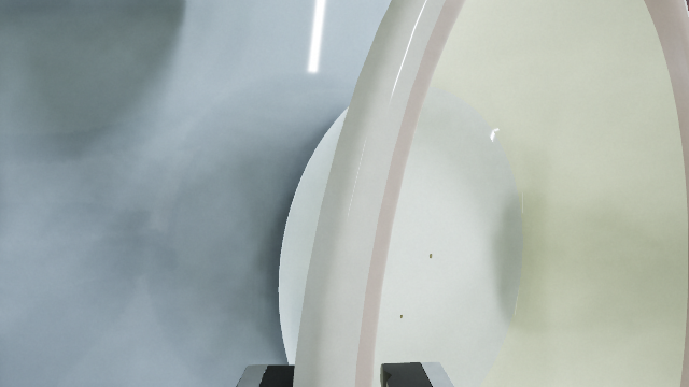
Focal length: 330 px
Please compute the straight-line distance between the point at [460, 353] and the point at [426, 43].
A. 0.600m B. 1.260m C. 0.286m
C
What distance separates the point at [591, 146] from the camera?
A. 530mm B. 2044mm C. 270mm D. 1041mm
C
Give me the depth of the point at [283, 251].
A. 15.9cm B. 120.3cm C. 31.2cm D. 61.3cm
A
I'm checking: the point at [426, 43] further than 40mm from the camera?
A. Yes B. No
A
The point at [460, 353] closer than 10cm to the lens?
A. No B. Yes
A
